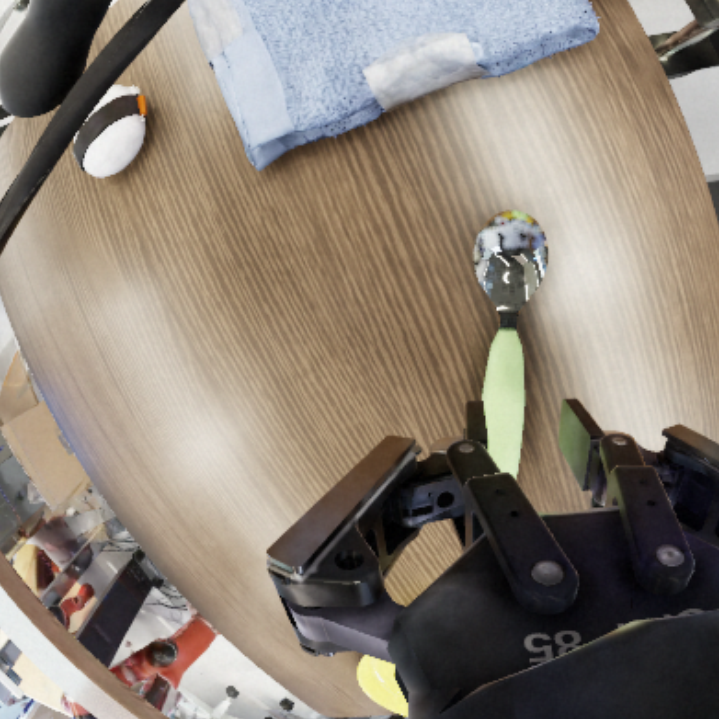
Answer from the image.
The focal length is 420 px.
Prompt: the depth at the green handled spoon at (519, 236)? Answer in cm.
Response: 16.1

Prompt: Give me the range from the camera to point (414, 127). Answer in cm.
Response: 16.4

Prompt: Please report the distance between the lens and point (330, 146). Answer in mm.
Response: 174

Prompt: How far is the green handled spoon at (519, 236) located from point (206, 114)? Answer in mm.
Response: 166

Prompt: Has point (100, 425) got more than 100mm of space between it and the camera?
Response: yep

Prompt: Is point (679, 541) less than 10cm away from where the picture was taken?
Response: yep

